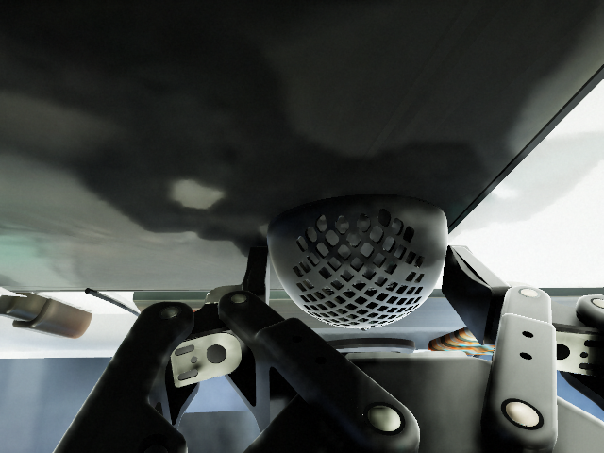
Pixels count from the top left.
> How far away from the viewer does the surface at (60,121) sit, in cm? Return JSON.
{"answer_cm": 9.2}
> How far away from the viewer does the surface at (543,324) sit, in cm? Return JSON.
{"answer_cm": 10.1}
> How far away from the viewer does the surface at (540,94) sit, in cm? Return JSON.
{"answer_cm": 8.8}
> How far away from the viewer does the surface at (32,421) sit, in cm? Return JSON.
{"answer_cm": 52.2}
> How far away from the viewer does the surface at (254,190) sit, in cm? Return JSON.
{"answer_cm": 12.3}
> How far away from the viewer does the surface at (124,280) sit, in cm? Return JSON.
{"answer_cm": 20.4}
